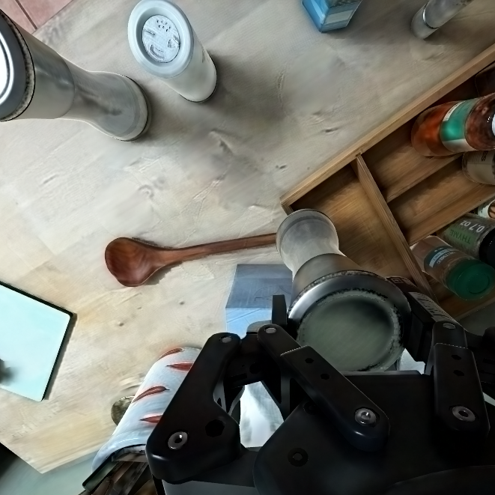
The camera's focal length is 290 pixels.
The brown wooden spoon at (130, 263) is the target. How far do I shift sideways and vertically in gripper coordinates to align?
Go 23.7cm left and 5.0cm down.

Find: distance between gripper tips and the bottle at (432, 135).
Estimated at 24.1cm.

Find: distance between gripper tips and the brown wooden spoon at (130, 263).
Estimated at 33.4cm.

